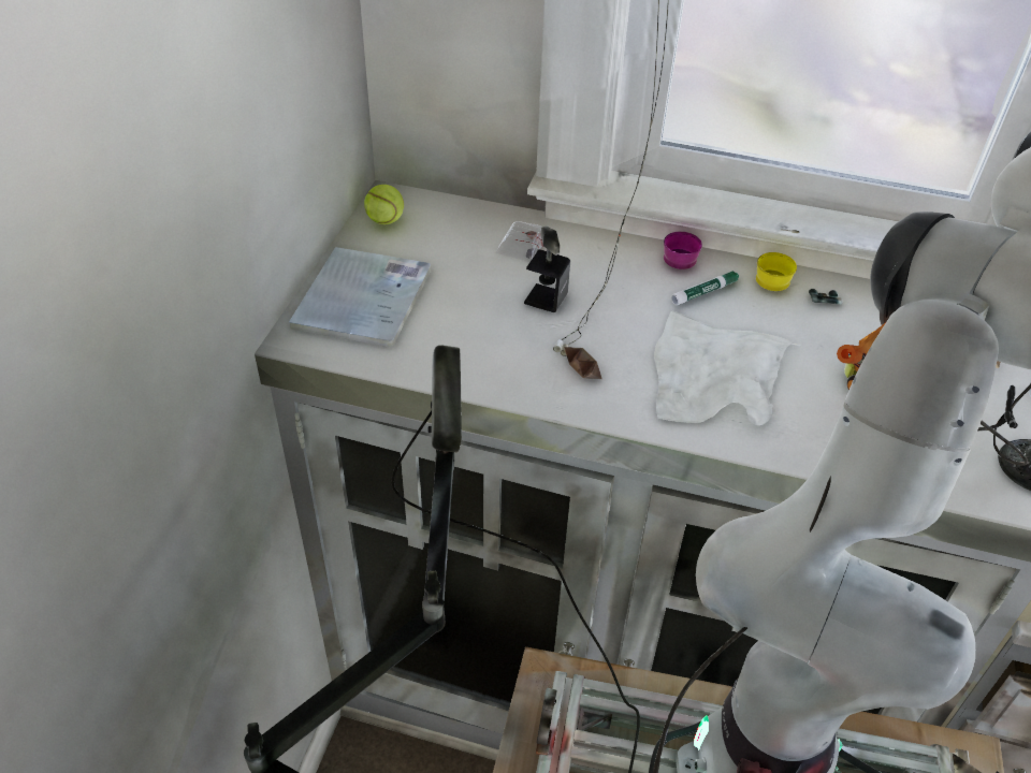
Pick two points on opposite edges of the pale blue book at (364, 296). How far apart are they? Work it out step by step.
Real span: about 15.9 cm
Edges: (310, 287), (413, 305)
Span in pixels = sqrt((413 - 310)^2 + (305 - 287)^2) = 105 px
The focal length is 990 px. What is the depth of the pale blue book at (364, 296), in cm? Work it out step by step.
Distance from the camera = focal length * real span / span in pixels = 990 * 15.9 / 105 = 149.9 cm
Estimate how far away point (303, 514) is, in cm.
167.6
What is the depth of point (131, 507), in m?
1.158
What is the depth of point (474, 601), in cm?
172.4
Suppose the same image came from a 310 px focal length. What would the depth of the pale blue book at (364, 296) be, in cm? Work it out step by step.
Distance from the camera = focal length * real span / span in pixels = 310 * 15.9 / 105 = 46.9 cm
